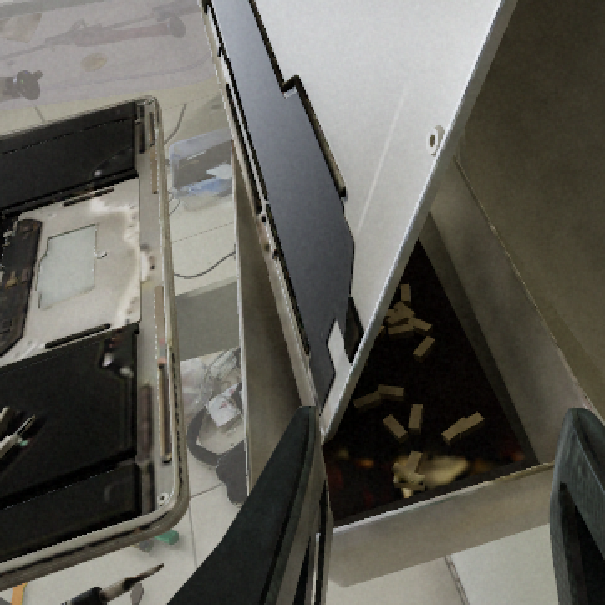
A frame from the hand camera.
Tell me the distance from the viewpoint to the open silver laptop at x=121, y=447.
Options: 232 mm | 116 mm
232 mm
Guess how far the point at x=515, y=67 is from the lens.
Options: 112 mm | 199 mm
199 mm
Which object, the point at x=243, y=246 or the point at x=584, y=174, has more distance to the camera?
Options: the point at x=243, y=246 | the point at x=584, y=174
the point at x=243, y=246
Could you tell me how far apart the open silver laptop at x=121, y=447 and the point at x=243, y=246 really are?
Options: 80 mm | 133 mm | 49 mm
80 mm
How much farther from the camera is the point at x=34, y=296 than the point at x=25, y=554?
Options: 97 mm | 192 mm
97 mm
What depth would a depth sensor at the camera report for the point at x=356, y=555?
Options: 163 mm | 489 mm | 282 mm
163 mm
